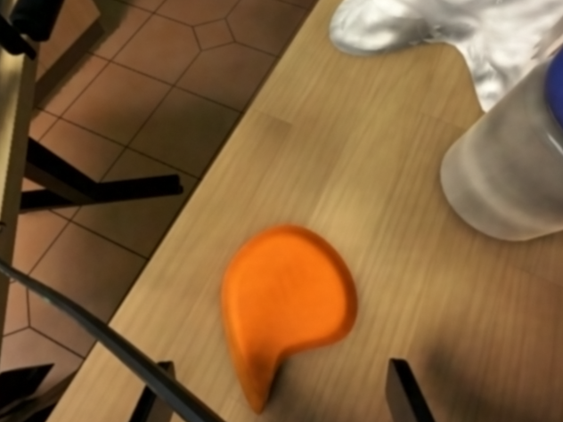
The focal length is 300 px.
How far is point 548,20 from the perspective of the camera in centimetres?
22.5

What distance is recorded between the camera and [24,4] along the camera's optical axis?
423mm

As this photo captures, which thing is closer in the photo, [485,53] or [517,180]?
[517,180]

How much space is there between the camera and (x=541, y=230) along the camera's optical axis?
166mm

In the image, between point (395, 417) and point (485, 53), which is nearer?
point (395, 417)

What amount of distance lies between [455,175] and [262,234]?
0.422 feet

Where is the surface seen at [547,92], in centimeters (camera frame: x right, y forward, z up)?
(11.3, 12.3, 5.1)

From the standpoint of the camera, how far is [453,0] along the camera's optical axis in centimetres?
26.2

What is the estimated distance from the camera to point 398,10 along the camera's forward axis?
222mm

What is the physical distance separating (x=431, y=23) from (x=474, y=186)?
161 mm

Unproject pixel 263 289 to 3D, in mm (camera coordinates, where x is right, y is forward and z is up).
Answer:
(-10, 171, -45)

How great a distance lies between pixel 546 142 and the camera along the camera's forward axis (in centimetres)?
12.5

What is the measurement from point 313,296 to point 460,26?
25.5cm

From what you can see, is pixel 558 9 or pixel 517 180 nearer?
pixel 517 180

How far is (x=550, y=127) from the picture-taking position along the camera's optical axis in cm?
12.5

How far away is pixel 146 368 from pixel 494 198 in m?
0.182

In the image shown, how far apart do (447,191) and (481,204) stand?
2.5 cm

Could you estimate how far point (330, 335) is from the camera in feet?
0.548

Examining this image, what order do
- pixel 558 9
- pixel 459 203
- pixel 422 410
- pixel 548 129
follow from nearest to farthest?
pixel 422 410 → pixel 548 129 → pixel 459 203 → pixel 558 9

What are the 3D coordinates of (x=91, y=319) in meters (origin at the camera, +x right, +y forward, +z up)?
(-0.043, 0.068, -0.024)

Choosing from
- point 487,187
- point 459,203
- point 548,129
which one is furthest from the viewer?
point 459,203

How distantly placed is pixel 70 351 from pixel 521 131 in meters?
1.296

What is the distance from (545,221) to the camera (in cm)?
15.4
